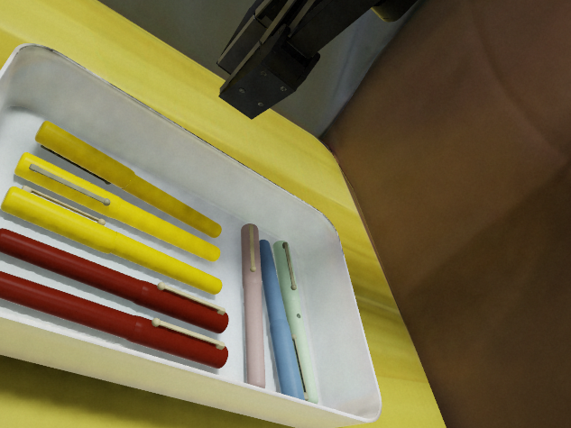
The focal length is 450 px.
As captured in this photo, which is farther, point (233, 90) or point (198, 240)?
point (198, 240)

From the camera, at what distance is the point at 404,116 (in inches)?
23.26

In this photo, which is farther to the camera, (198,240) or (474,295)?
(474,295)

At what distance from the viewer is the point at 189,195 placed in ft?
1.163

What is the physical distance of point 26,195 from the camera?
0.228 m

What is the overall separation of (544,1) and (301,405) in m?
0.496

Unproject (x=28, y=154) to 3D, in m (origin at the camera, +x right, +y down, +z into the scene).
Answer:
(-0.145, -0.033, 0.245)

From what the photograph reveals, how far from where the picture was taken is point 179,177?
0.344 m

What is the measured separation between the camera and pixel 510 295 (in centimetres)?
44.2

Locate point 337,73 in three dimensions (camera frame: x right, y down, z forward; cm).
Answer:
(6.6, -18.3, 61.4)

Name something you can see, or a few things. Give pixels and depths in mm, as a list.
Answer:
- yellow pen (207, 226): 329 mm

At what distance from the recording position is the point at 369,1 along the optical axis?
22.1 centimetres

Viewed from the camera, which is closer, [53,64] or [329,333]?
[53,64]

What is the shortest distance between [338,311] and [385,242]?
0.251 meters

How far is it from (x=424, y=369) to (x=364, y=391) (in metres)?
0.211

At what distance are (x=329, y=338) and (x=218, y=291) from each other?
0.318 ft

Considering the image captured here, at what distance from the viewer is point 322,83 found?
2.018 feet

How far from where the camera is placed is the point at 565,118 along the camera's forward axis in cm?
45.8
